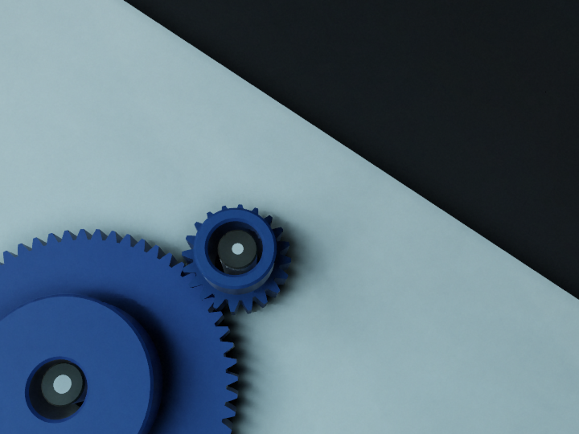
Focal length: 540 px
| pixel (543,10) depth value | 15.0 cm |
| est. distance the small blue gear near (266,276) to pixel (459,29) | 9.1 cm |
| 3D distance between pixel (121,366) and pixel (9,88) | 7.7 cm |
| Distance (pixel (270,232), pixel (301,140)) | 3.5 cm |
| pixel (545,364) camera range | 12.0 cm |
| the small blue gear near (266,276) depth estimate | 10.2 cm |
